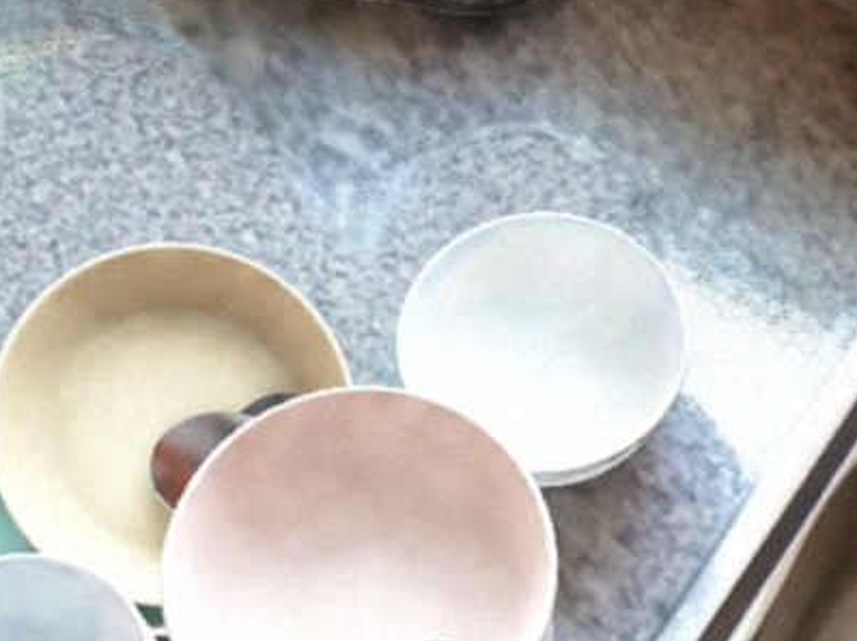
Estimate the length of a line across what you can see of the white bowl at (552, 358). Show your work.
True size ≈ 11.6 cm
Opposite edges: (437, 253), (662, 419)
Apparent size = sqrt((662 - 437)^2 + (419 - 253)^2) = 280 px
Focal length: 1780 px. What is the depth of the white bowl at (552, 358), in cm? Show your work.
Distance = focal length * true size / apparent size = 1780 * 11.6 / 280 = 73.7 cm
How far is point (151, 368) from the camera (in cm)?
74.9
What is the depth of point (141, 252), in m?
0.72
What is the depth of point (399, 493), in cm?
57.2
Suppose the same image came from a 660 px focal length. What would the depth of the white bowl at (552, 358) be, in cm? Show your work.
Distance = focal length * true size / apparent size = 660 * 11.6 / 280 = 27.3 cm
